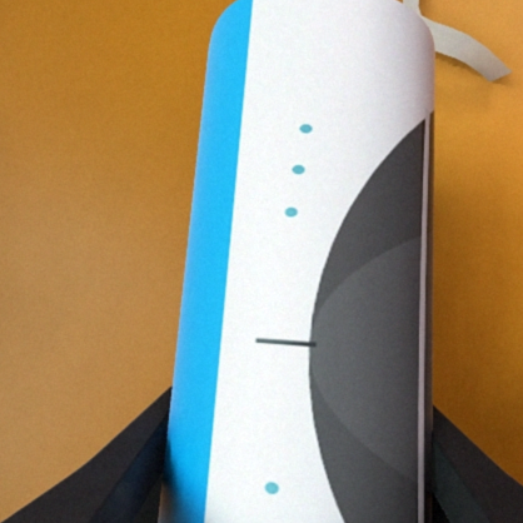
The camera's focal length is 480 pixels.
Query: Measured only along the gripper's pointing direction, how far away from the fingertips is the wavy strip at (452,46) (cm)? A rough figure will do.
Result: 12 centimeters
Query: Which way should the end effector shift to line up with the wavy strip at (452,46), left or right?
Result: right
Query: vertical offset, wrist-cam image, gripper line to the wavy strip at (452,46)
In cm, please. A rough figure will do.
Result: 7 centimeters up
